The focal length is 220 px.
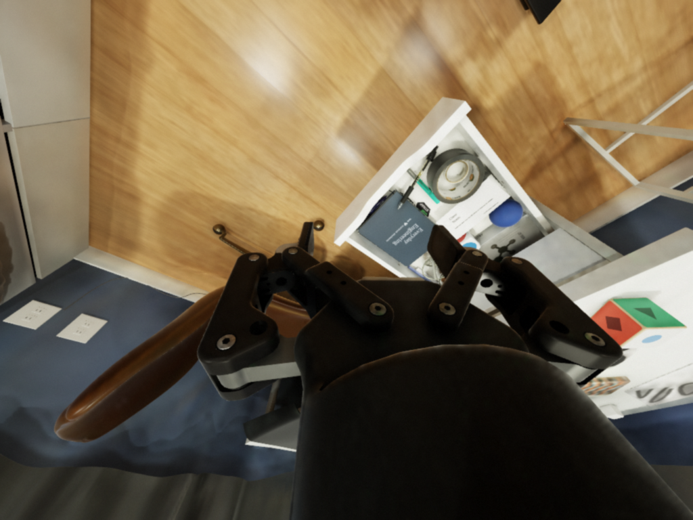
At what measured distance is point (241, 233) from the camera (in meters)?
1.174

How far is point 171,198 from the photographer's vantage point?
3.451 feet

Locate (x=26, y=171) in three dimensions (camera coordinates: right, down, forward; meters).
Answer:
(-1.082, -0.298, 0.735)

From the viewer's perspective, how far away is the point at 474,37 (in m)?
0.691

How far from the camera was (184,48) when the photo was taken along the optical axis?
717 millimetres

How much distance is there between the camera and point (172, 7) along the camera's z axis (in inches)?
26.02

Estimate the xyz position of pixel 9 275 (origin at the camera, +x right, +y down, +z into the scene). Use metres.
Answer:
(-1.374, 0.062, 0.887)

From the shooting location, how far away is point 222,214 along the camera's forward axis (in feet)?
3.611

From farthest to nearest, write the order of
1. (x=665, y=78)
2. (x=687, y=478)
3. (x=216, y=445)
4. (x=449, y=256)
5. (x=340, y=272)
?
(x=216, y=445), (x=665, y=78), (x=687, y=478), (x=449, y=256), (x=340, y=272)

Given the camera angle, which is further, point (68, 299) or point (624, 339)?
point (68, 299)

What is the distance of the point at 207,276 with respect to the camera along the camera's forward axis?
138.1 centimetres

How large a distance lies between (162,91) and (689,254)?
137.2cm

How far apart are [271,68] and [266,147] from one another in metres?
0.256

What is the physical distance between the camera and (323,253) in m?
1.250

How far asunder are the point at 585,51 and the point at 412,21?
575 mm

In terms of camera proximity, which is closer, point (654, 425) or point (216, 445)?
point (654, 425)

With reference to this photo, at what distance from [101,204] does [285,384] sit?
139.1cm
